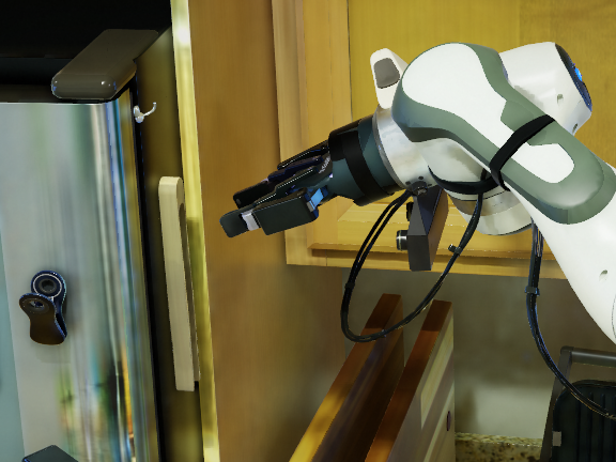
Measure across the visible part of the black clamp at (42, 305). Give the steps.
Real span ≈ 6.8 cm
Endpoints: (42, 270), (43, 344)
Span in pixels = sqrt((43 - 42)^2 + (344 - 270)^2) = 74 px
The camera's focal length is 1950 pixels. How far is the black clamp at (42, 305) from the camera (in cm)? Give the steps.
Depth = focal length * real span / span in pixels = 1950 * 6.8 / 74 = 179.2 cm
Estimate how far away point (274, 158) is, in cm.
219.4
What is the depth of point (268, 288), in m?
2.197
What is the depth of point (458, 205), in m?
1.655
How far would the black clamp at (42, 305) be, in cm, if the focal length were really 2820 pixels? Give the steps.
Depth = focal length * real span / span in pixels = 2820 * 6.8 / 74 = 259.1 cm
